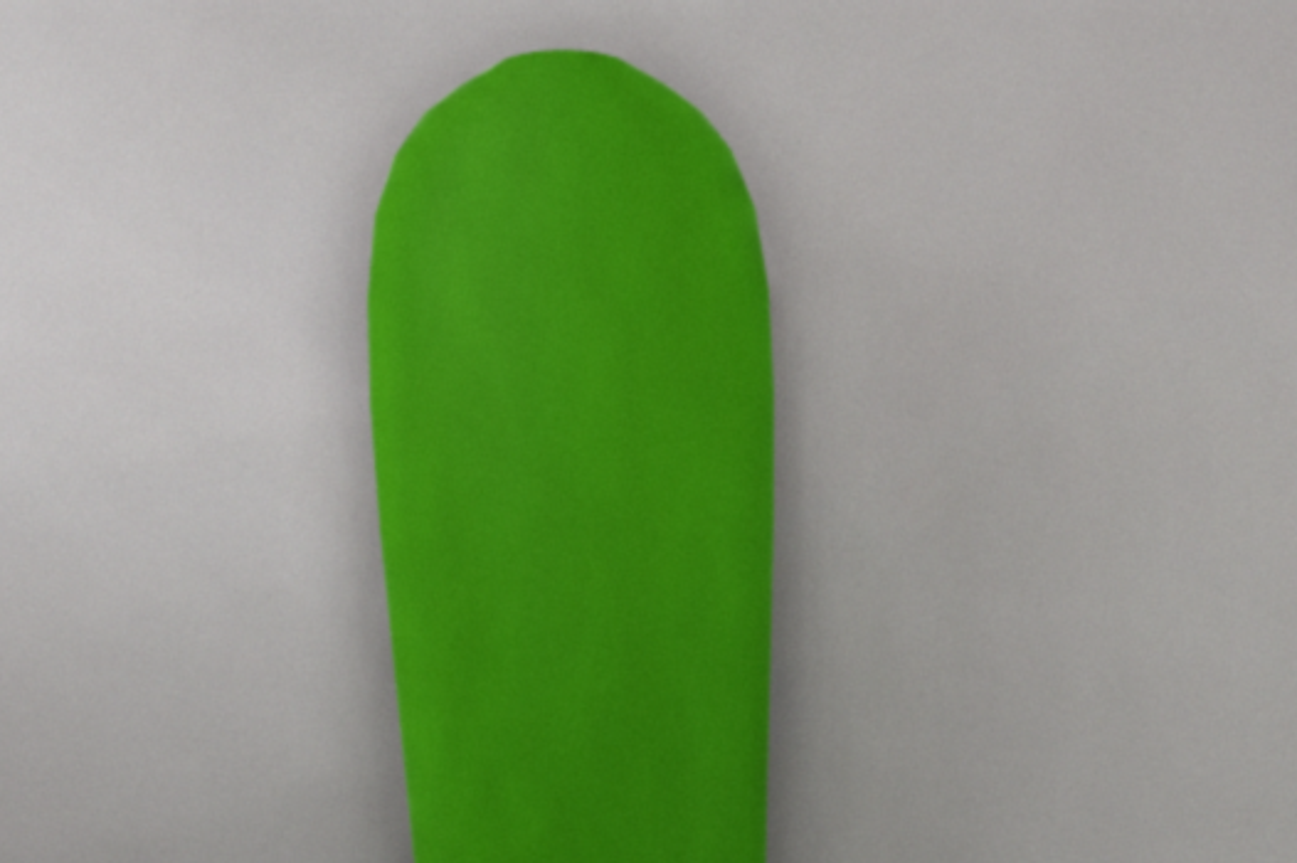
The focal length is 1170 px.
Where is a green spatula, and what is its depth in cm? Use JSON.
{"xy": [531, 817], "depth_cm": 7.3}
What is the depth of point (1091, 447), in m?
0.097
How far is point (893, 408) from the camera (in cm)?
9.6
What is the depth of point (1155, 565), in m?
0.097
